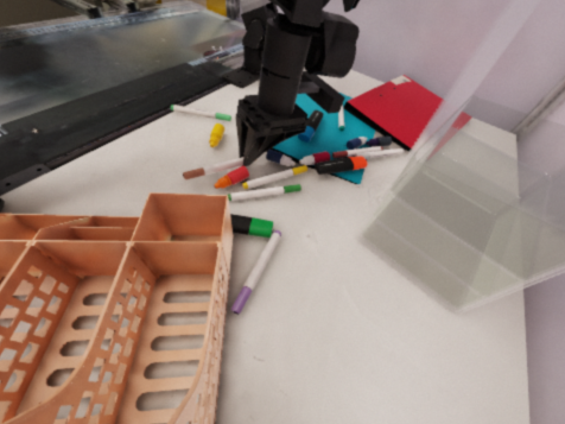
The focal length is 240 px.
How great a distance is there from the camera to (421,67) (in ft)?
2.320

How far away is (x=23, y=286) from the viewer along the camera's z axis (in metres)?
0.280

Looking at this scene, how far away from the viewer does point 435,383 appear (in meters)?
0.263

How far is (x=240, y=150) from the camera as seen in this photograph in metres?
0.411

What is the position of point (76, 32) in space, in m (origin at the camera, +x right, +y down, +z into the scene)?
(-0.562, -0.492, 0.699)

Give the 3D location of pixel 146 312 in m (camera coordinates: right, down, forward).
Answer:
(-0.147, 0.110, 0.274)

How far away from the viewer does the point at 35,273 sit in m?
0.282

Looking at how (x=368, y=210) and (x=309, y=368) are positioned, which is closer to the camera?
(x=309, y=368)

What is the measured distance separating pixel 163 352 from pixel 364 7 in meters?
0.948

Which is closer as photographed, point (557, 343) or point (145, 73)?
point (557, 343)

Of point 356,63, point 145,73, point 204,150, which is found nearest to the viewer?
point 204,150

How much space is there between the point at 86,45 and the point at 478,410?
1.055 m

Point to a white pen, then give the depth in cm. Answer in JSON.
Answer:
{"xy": [266, 178], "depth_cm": 41.4}

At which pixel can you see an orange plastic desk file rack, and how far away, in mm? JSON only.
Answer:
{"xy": [173, 233], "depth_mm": 340}

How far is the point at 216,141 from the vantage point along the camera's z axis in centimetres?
45.5

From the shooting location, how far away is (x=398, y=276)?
339 millimetres

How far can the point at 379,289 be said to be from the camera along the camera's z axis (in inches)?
12.78

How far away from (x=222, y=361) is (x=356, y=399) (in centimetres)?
14.8

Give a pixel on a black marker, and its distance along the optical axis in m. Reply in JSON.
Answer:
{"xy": [344, 166], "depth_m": 0.442}

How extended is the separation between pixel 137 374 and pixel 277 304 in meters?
0.151
